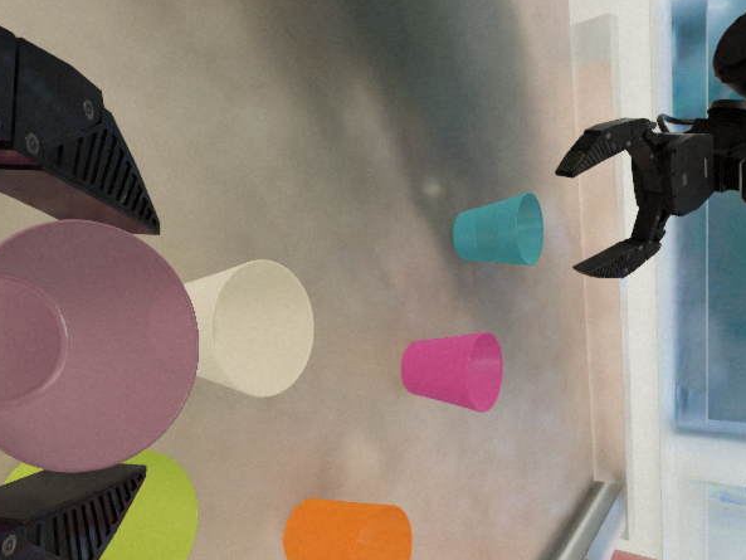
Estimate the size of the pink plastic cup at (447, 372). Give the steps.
Actual span ≈ 10.7 cm
Edges: (401, 372), (502, 372)
Apparent span = 502 − 401 = 101 px
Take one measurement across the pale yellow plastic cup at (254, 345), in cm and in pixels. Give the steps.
Actual span ≈ 8.2 cm
Edges: (243, 264), (262, 397)
Apparent span = √((262 − 243)² + (397 − 264)²) = 134 px
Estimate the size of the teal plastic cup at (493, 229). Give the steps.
Actual span ≈ 10.7 cm
Edges: (452, 229), (543, 229)
Apparent span = 543 − 452 = 91 px
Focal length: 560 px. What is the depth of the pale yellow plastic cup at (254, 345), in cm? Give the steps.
Distance = focal length × actual span / apparent span = 560 × 8.2 / 134 = 34.3 cm
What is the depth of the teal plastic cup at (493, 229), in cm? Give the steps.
Distance = focal length × actual span / apparent span = 560 × 10.7 / 91 = 65.8 cm
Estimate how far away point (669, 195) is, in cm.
58.6
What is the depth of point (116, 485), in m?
0.170
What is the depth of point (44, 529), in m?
0.135
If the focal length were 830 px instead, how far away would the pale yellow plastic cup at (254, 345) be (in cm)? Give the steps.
Distance = focal length × actual span / apparent span = 830 × 8.2 / 134 = 50.8 cm
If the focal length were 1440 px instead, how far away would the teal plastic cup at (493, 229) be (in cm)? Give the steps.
Distance = focal length × actual span / apparent span = 1440 × 10.7 / 91 = 169.3 cm
